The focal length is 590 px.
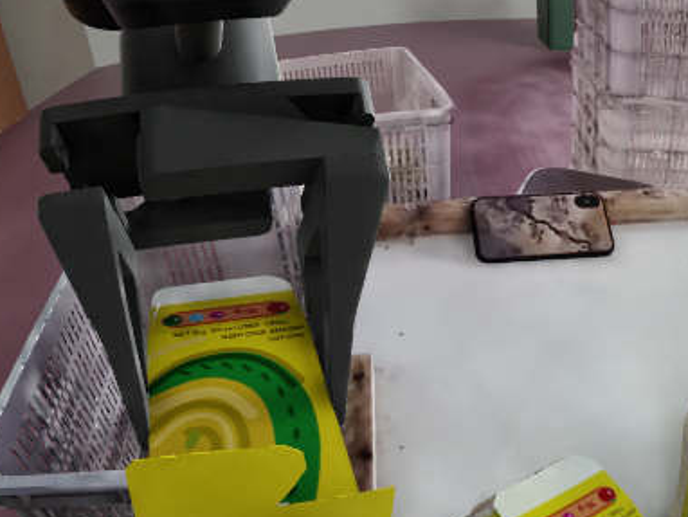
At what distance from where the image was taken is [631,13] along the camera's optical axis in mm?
971

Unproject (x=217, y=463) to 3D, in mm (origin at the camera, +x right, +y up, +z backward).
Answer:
(-22, -36, -98)

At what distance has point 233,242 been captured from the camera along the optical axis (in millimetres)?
985

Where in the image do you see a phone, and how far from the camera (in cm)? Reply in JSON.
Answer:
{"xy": [512, 220], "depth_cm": 58.7}

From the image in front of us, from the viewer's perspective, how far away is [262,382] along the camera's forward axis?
0.587 feet

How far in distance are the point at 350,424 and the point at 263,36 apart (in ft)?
0.874

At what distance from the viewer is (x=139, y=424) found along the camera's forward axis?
0.519 ft

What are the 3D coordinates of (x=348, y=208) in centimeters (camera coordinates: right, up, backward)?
(0.1, 1.4, -16.7)

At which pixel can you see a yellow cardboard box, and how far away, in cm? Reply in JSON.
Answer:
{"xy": [229, 393], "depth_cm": 17.4}

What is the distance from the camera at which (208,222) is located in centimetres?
20.3

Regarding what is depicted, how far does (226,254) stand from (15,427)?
0.527 m

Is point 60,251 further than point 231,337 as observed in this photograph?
No

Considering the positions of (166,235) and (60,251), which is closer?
(60,251)

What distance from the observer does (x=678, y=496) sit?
29.0cm

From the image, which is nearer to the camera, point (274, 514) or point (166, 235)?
point (274, 514)

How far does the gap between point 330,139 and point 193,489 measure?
0.107 m

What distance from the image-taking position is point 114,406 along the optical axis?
775 mm

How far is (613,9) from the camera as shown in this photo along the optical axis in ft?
3.270

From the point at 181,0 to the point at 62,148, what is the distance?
79 mm
